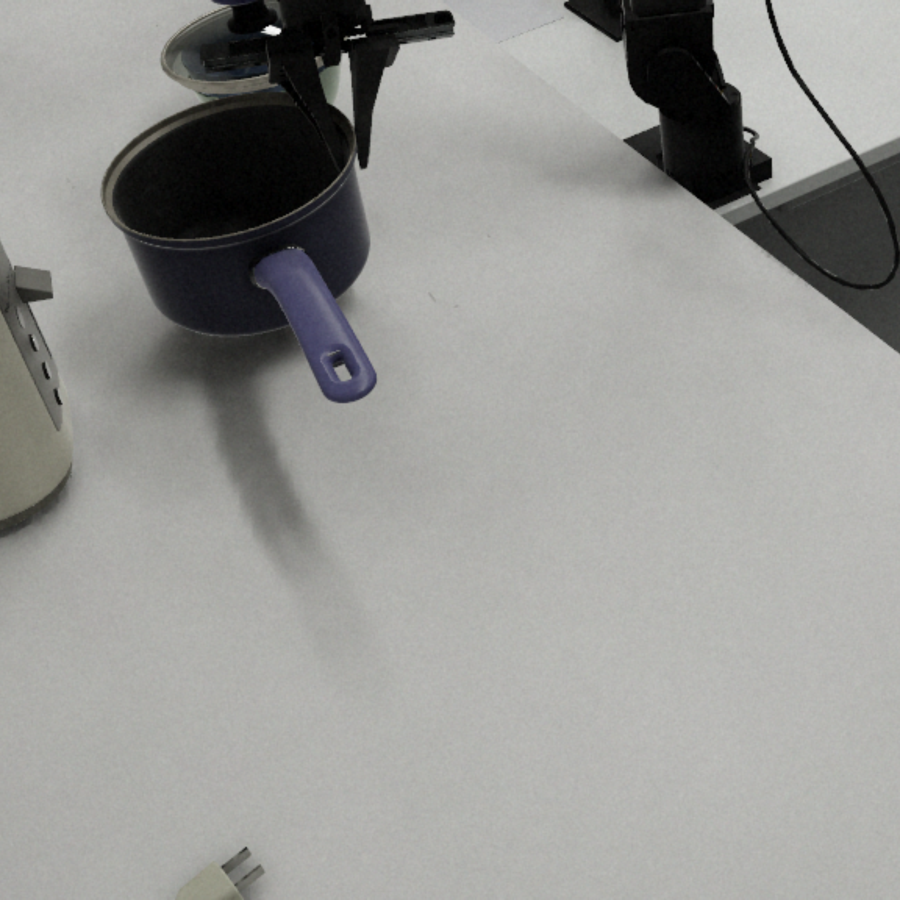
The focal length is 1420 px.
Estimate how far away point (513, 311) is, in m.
0.979
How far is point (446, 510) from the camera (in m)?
0.845
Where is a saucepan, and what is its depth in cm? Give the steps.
Pixel: (271, 189)
Edge pixels: (139, 271), (370, 237)
Span in pixels = √((370 − 139)² + (271 − 237)²) = 233 px
Actual span ≈ 15.6 cm
Distance from the camera = focal length × actual span / span in pixels = 1420 × 15.6 / 233 = 95.1 cm
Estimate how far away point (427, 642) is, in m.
0.770
